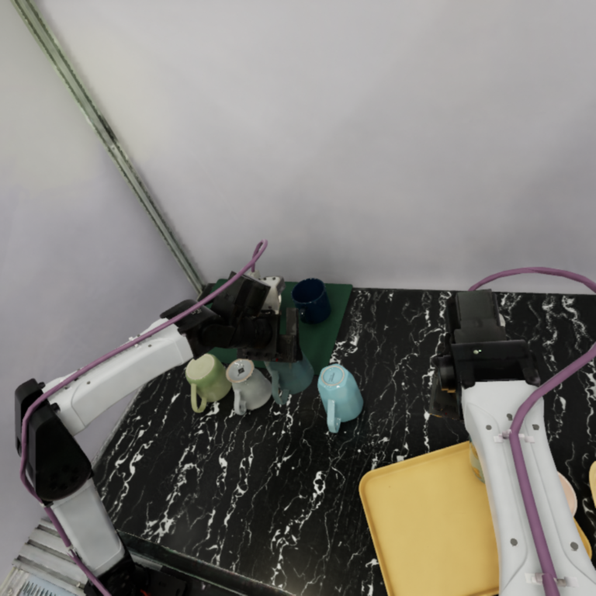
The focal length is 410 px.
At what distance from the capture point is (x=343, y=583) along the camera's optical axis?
26.30 inches

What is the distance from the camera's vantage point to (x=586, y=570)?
0.804ft

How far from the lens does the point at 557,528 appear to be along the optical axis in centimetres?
26.5

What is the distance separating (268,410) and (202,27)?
78.7 cm

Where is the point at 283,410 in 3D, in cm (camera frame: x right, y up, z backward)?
(-3.2, -25.3, -92.3)

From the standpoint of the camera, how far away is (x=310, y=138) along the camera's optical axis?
34.55 inches

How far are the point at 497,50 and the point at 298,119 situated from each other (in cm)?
37.4

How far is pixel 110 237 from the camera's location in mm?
1041

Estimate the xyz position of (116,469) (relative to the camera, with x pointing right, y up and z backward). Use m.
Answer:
(-0.413, -0.390, -0.940)

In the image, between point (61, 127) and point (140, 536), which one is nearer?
point (140, 536)

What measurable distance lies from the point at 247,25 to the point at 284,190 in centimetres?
34.7

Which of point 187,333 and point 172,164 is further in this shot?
point 172,164

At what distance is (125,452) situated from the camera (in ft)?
3.168

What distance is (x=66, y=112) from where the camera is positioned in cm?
91.8

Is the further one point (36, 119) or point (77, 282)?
point (77, 282)

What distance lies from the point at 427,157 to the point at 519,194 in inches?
7.95

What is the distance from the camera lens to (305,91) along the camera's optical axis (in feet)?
2.648
